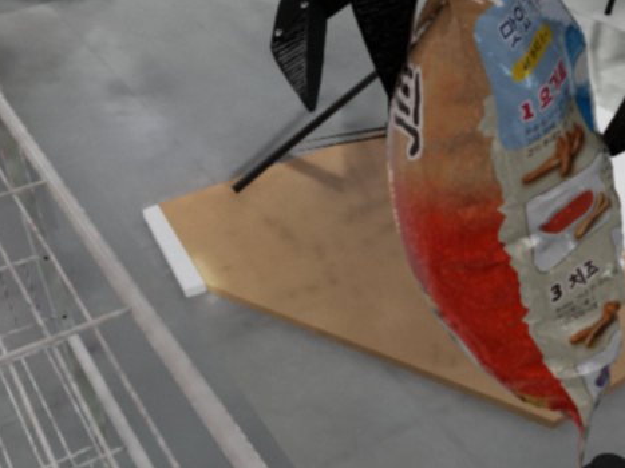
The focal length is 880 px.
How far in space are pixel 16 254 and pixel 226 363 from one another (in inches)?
26.75

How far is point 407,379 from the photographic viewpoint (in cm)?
169.8

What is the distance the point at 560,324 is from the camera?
0.985 ft

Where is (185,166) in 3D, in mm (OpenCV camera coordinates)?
(-349, -185, 2406)

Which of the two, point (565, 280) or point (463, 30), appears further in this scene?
point (565, 280)

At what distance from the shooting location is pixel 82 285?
1.997 metres

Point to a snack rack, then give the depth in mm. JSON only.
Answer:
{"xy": [86, 393], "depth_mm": 937}

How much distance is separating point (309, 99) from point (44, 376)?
54.16 inches

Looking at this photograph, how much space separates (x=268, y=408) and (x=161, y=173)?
0.942 m

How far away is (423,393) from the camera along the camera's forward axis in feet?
5.458

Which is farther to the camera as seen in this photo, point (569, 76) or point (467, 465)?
point (467, 465)

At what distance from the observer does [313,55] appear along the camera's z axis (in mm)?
565

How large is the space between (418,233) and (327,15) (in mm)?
322

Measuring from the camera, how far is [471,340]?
31.3 cm

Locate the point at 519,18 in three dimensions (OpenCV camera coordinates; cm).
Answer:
(6.0, -6.2, 25.7)

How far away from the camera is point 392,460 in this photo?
1536 mm

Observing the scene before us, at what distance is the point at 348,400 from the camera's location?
1.660 metres

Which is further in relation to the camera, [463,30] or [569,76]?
[569,76]
